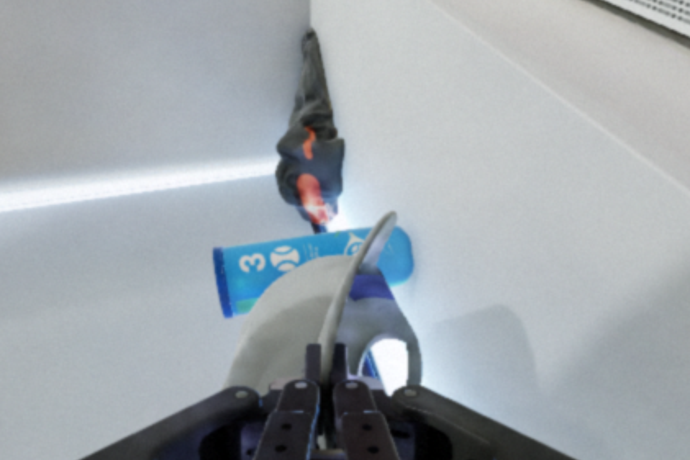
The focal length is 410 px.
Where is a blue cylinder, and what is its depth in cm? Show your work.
Position in the image: (218, 264)
Opposite edges: (215, 247), (229, 318)
Apparent size = √((229 - 215)² + (318 - 247)²) = 72 px
Real size ≈ 7.5 cm
Depth = focal length · real size / apparent size = 410 · 7.5 / 72 = 42.7 cm
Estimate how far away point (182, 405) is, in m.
0.542
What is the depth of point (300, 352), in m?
0.226
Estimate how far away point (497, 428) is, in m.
0.111
